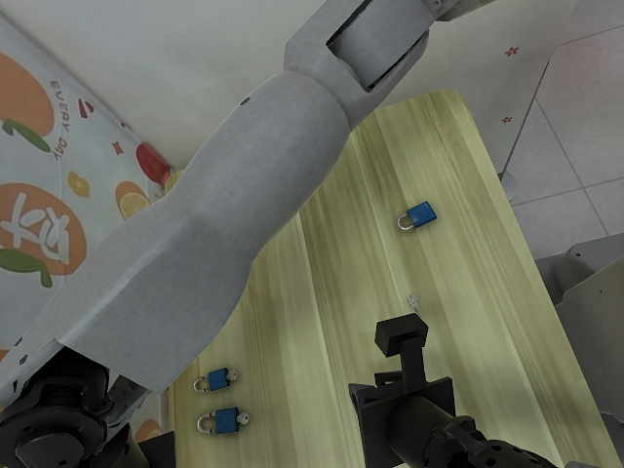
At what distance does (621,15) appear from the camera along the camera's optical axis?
1493 millimetres

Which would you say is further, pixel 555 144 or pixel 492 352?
pixel 555 144

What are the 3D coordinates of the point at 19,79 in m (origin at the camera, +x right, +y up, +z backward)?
(-0.406, 0.215, -0.538)

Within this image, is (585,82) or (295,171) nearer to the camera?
(295,171)

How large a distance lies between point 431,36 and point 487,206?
0.971 ft

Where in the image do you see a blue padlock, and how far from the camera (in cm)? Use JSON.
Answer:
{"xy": [219, 377], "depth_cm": 60.8}

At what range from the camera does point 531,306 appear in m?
0.545

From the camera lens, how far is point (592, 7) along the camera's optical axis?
1.537 metres

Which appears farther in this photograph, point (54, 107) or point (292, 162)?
point (54, 107)

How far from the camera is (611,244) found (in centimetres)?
89.3

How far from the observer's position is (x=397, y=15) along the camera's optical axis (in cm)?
36.2

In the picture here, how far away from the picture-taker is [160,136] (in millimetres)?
749

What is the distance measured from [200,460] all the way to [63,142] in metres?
0.519

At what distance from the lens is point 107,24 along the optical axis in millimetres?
531

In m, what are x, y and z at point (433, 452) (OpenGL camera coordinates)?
(0.093, -0.168, -0.298)

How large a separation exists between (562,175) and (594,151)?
14.0 centimetres

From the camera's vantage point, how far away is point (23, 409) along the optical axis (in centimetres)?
23.7

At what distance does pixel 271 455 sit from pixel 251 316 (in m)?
0.207
